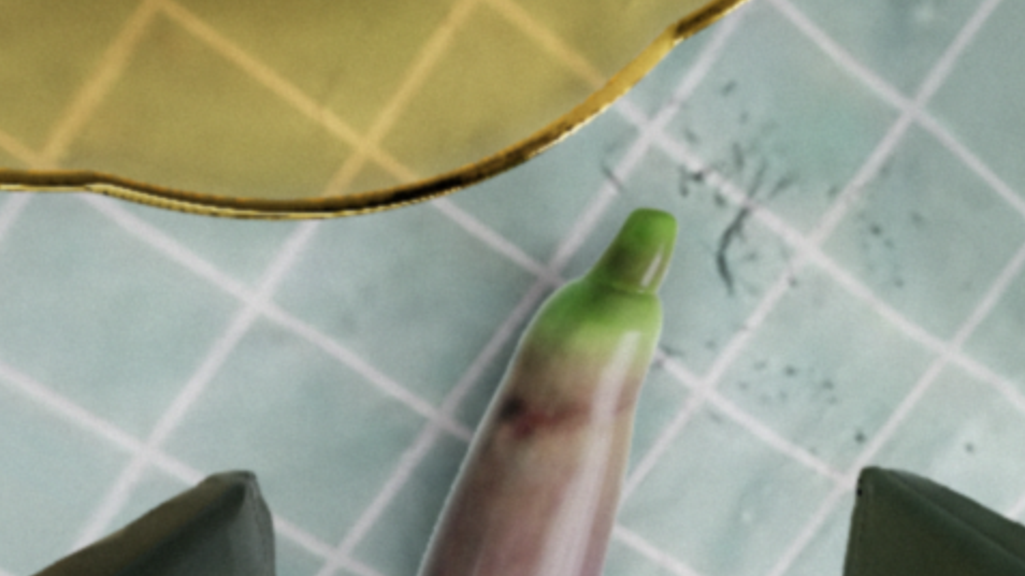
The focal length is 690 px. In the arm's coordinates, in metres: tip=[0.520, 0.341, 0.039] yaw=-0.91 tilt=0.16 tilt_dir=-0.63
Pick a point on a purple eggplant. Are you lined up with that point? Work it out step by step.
Purple eggplant: pixel (559, 407)
Going straight down, the gripper lands at: (523, 400)
Offset right in the image: about 0.006 m
Offset up in the image: about -0.001 m
Image right, in the arm's axes = (cos(yaw), sin(yaw)) = (cos(-0.91), sin(-0.91)) = (0.614, -0.790)
Image up, in the arm's axes = (-sin(yaw), cos(yaw)) = (0.790, 0.614)
Move = offset right * image right + offset up * image up = 0.006 * (0.614, -0.790) + (-0.001) * (0.790, 0.614) = (0.003, -0.005) m
New position = tip + move = (0.520, 0.341) + (0.003, -0.005) = (0.523, 0.336) m
Length of the move = sqrt(0.003^2 + (-0.005)^2) = 0.006 m
Lined up (within 0.02 m)? 0.006 < 0.02, so yes
